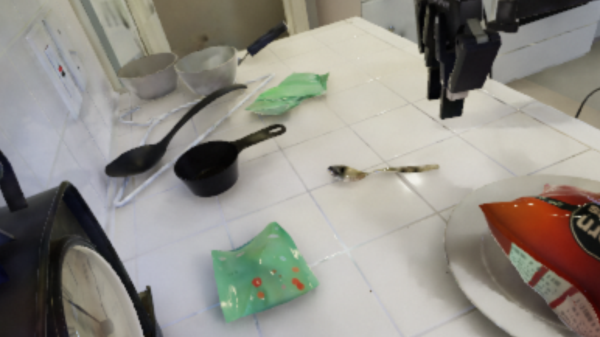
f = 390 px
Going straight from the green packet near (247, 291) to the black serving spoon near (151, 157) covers 336 mm.
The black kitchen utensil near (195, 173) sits 563 mm from the camera.
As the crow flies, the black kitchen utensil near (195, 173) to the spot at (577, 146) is 498 mm.
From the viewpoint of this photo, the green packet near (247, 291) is 370 mm away.
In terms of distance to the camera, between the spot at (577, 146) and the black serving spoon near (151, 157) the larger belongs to the black serving spoon near (151, 157).
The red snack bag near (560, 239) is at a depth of 293 mm.
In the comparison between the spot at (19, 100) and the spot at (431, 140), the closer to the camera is the spot at (19, 100).
